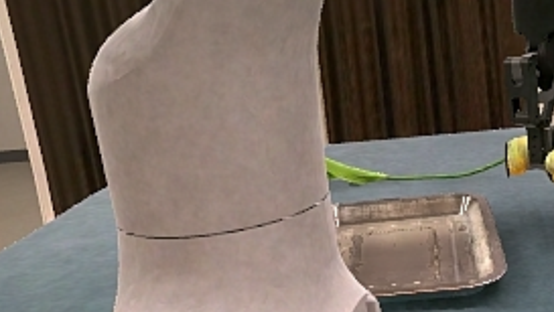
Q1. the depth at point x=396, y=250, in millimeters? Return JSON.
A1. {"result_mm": 780}

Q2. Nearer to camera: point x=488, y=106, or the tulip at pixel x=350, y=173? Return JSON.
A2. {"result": "tulip at pixel x=350, y=173"}

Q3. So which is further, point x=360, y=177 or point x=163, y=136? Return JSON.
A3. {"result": "point x=360, y=177"}

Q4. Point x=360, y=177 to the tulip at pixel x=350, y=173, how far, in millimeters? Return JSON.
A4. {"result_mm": 13}

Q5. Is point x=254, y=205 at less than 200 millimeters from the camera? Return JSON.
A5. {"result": false}

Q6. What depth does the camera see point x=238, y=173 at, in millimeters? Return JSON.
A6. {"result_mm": 394}

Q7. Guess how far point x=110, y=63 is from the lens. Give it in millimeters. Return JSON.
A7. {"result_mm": 398}

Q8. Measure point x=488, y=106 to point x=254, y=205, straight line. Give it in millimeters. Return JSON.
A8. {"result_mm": 1129}

